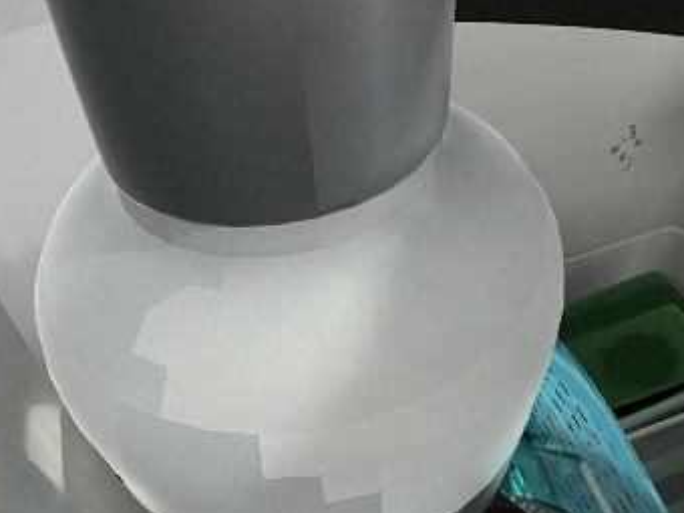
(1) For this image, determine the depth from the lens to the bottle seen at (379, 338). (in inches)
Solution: 1.5
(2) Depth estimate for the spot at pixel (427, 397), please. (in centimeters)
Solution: 3.8
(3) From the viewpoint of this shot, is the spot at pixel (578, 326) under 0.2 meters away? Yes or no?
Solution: no
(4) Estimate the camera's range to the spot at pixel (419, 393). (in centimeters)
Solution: 3.8
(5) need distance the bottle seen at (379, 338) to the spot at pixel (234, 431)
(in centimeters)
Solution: 1.1
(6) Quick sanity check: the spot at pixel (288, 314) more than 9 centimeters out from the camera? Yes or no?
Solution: no
